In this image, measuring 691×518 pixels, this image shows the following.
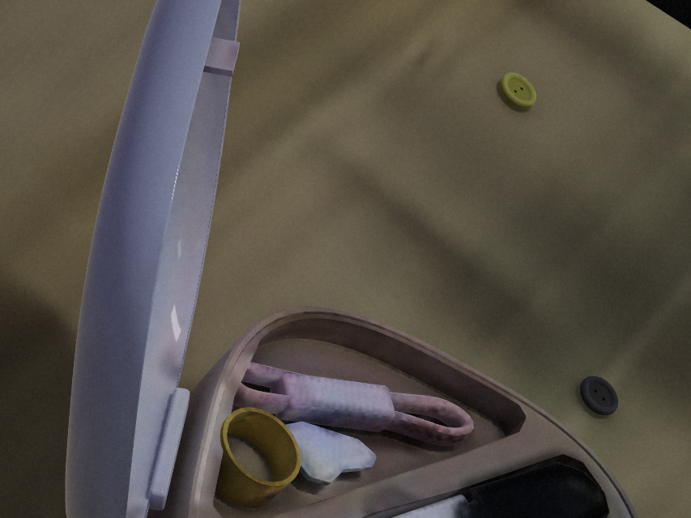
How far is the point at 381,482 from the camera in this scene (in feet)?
2.039

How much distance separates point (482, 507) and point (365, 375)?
0.138 ft

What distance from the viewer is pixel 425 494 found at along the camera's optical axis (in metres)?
0.627

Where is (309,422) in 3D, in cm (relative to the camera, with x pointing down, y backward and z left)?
(3.6, -63.0, 0.8)

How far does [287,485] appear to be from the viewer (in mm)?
618

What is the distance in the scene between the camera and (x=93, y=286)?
505 millimetres

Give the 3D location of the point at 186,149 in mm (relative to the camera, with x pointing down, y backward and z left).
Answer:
(-23, -614, 34)

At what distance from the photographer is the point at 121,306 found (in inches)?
19.68

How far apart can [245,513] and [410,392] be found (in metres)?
0.065

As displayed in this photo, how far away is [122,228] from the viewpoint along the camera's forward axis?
50.1 cm

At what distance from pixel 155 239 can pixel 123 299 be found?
0.012 m

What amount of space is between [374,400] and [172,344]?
1.92 inches

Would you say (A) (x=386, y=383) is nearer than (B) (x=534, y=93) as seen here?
Yes

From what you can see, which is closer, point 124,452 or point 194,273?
point 124,452

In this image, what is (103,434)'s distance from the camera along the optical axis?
0.515m

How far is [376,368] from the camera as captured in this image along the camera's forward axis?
654 mm

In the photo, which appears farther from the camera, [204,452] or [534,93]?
[534,93]
